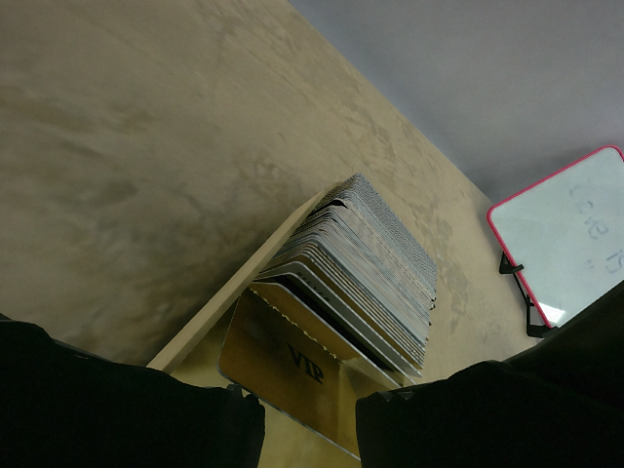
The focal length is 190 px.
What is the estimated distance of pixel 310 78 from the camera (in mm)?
194

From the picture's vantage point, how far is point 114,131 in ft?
0.30

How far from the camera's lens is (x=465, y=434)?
0.02 meters

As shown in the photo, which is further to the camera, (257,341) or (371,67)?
(371,67)

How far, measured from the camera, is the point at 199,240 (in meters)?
0.10

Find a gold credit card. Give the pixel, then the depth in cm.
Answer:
(256,335), 7.6 cm

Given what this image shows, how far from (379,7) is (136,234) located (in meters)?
0.37

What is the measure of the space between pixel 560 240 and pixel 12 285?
718mm

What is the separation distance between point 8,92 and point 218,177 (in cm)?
7.9

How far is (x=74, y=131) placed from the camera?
83 mm

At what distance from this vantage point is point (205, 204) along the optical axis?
106mm

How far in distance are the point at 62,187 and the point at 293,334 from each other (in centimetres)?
12.2

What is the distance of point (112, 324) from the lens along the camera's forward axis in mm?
75

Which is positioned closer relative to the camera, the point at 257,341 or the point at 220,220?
the point at 257,341

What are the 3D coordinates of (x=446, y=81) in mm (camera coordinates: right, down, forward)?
(224, -255, 311)

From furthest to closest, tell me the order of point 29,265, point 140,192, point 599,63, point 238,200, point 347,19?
point 599,63, point 347,19, point 238,200, point 140,192, point 29,265

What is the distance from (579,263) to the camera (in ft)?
1.30

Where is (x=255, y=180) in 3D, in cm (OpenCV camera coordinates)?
(-3.9, -3.7, 12.8)

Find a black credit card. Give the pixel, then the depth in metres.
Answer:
(380, 371), 0.073 metres
